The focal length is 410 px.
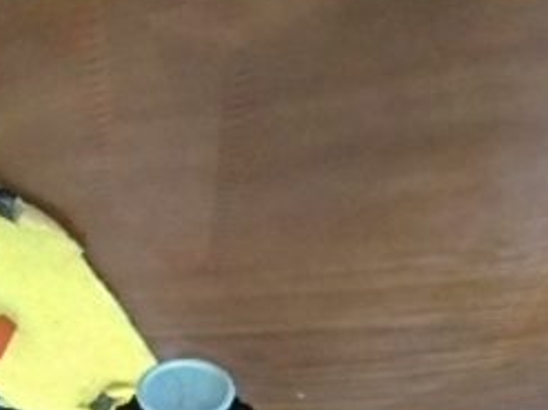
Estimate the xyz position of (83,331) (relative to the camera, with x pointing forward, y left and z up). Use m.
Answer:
(0.214, 0.110, -0.073)

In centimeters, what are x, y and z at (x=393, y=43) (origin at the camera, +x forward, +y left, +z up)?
(11.5, -3.7, 4.8)

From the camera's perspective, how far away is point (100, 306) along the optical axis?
0.646 ft

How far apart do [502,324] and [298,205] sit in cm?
13.1

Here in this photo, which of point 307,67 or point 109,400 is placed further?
point 109,400

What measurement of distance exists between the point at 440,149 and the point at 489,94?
0.026m

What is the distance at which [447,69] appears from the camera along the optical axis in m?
0.118

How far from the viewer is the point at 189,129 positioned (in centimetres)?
13.6

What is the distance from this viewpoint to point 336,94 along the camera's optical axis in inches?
4.98

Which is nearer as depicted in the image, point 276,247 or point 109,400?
point 276,247

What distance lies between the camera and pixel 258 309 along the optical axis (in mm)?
192

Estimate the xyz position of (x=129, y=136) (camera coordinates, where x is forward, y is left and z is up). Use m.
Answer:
(0.138, 0.050, 0.025)

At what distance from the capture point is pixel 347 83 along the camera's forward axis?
4.88 inches

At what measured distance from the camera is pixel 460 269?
0.550 feet

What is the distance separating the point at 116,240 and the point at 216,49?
0.096m

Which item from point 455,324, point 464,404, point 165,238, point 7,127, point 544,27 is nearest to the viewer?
point 544,27

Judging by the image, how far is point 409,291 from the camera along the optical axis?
178mm

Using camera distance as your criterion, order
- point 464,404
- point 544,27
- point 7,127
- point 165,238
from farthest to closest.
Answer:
point 464,404 → point 165,238 → point 7,127 → point 544,27

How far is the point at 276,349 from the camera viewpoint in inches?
8.33

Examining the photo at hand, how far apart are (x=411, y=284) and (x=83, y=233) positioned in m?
0.147

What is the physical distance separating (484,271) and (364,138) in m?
0.087

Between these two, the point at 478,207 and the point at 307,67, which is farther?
the point at 478,207

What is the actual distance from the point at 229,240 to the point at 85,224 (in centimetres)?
6.3
